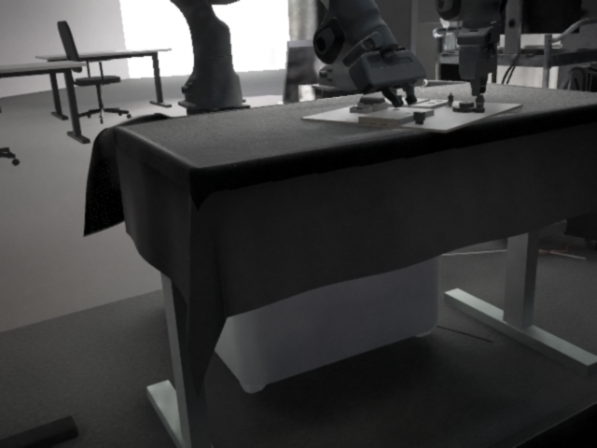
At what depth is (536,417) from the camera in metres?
1.650

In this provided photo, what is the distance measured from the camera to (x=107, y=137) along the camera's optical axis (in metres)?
1.600

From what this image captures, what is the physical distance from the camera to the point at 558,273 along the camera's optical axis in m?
2.520

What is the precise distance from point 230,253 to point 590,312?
1.604 meters

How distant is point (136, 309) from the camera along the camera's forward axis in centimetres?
239.4

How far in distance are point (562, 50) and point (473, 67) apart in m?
1.572

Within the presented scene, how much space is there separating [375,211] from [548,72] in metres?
1.518

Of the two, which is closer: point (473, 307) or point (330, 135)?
point (330, 135)

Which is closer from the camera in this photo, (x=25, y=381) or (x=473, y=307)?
(x=25, y=381)

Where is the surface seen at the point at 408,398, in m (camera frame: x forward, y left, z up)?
(1.761, -0.310, -0.492)

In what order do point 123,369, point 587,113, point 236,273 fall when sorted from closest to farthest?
1. point 236,273
2. point 587,113
3. point 123,369

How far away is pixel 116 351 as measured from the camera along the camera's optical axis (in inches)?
82.40

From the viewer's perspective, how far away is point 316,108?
1671 millimetres

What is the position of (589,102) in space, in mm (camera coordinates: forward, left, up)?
(1535, -716, 300)

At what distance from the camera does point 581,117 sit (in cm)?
147.8

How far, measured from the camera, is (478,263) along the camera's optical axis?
8.727 feet

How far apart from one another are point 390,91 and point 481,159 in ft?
0.832
